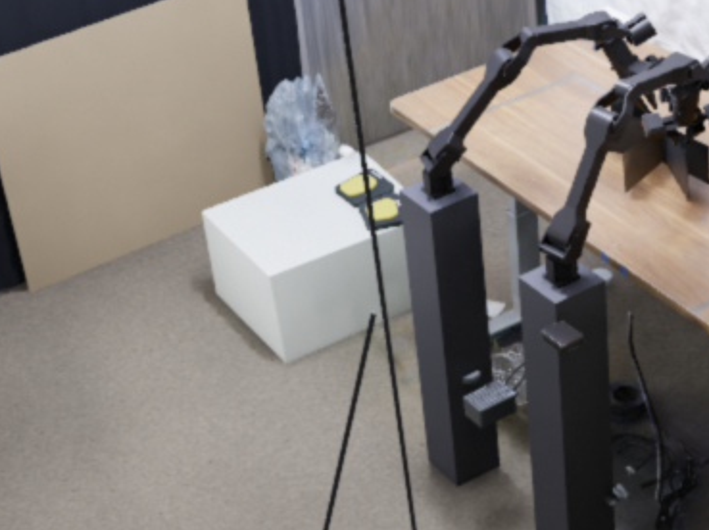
Give the depth of point 558,108 relative to the camera.
A) 8.4 ft
B) 15.7 ft
B
Check whether point 638,267 lies at a greater depth than point 521,246.
A) No
B) Yes
A
How far does the camera sit from point 243,275?
A) 18.0 ft
B) 11.1 ft
C) 6.9 ft
D) 4.3 ft
A
Looking at this photo, what's the depth of point 371,183?
A) 72.7 ft
B) 36.5 ft
C) 18.4 ft
C
Find the real distance, not the image one, between point 558,108 and point 243,275.
A) 6.5 ft
B) 2.4 ft
C) 4.0 ft
D) 10.8 ft
C
distance camera point 146,300
A) 12.1 ft
B) 19.1 ft
B
Please tell me the depth of point 218,114 as seen from the camera.
A) 13.7 ft
B) 28.3 ft
C) 19.7 ft
C
